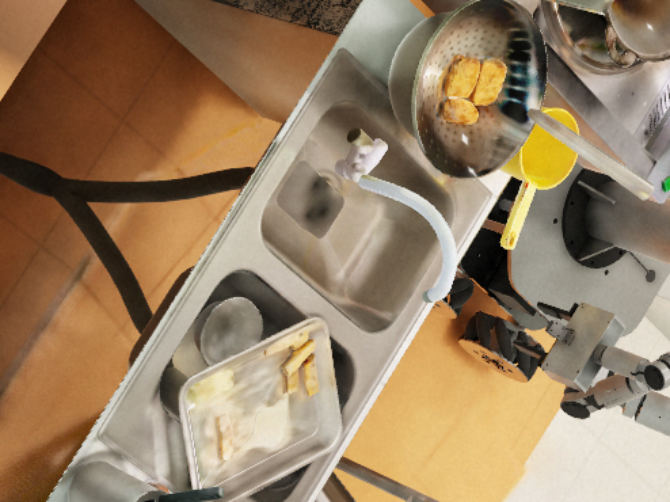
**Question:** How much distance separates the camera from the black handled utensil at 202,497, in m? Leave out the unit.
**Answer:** 3.98

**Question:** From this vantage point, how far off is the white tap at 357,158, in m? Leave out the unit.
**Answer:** 4.11

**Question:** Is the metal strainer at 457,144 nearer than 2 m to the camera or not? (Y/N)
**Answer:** N

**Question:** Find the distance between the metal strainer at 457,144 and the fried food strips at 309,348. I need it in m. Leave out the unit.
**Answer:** 0.44

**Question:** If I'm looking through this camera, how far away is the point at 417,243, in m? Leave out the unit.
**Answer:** 4.56

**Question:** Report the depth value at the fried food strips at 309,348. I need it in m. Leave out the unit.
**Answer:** 4.39

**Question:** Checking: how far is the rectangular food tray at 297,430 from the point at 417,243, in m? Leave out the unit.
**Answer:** 0.41

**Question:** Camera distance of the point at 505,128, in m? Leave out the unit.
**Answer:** 4.37

